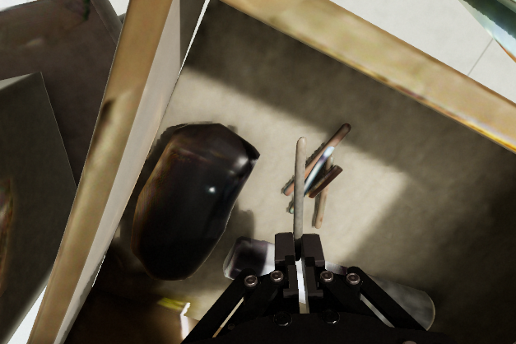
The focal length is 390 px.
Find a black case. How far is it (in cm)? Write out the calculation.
Location: (200, 173)
Opposite edges: (147, 179), (227, 223)
Apparent size = sqrt((227 - 147)^2 + (223 - 179)^2) = 91 px
Physical size ≈ 4.6 cm
Depth = focal length * physical size / apparent size = 390 * 4.6 / 91 = 19.7 cm
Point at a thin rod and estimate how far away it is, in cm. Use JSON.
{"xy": [300, 181], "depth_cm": 15.7}
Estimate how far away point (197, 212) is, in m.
0.19
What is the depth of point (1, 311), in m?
0.28
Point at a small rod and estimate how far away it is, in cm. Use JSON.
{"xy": [341, 132], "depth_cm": 19.6}
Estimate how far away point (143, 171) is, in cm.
20.8
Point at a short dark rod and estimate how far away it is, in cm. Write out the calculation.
Location: (318, 188)
Opposite edges: (308, 197), (339, 167)
Apparent size = sqrt((339 - 308)^2 + (197 - 167)^2) = 43 px
Physical size ≈ 2.4 cm
Depth = focal length * physical size / apparent size = 390 * 2.4 / 43 = 21.8 cm
